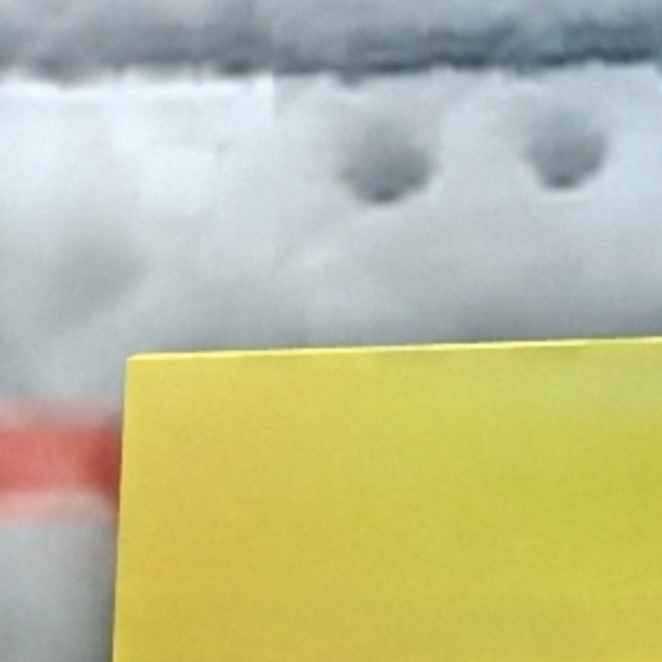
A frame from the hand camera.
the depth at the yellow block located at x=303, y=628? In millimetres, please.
119
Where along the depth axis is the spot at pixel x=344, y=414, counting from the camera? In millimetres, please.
125
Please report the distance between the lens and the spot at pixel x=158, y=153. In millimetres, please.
168
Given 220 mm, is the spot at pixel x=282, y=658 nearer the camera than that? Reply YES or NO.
YES
